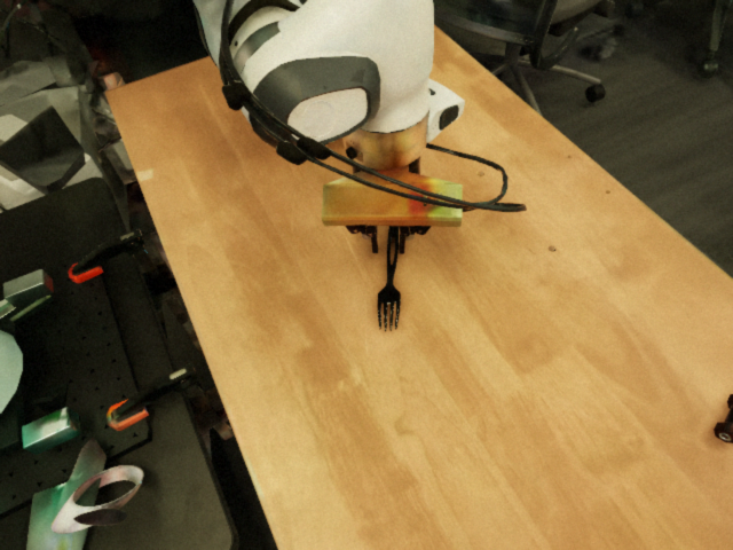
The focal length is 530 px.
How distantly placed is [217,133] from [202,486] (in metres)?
0.555

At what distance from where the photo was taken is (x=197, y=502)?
541mm

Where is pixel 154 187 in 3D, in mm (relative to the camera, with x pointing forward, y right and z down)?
(806, -321, -132)

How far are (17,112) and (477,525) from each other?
1714 mm

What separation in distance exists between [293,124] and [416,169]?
0.178 metres

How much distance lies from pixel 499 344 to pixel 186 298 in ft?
1.292

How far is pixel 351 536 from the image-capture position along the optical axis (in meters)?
0.508

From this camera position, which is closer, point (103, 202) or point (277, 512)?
point (277, 512)

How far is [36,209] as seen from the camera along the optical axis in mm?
802

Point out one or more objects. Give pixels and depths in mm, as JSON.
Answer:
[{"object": "black utensil", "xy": [388, 296], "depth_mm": 648}]

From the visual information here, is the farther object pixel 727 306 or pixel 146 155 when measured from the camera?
pixel 146 155

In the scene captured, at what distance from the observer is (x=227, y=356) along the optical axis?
630 millimetres

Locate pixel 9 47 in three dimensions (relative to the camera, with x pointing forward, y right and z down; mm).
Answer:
(1937, -1295, -825)

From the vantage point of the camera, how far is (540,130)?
32.27 inches

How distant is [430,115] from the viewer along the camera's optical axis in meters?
0.518

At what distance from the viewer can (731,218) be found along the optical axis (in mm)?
1622

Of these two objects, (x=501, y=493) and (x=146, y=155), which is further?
(x=146, y=155)

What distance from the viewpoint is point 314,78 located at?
0.404 m
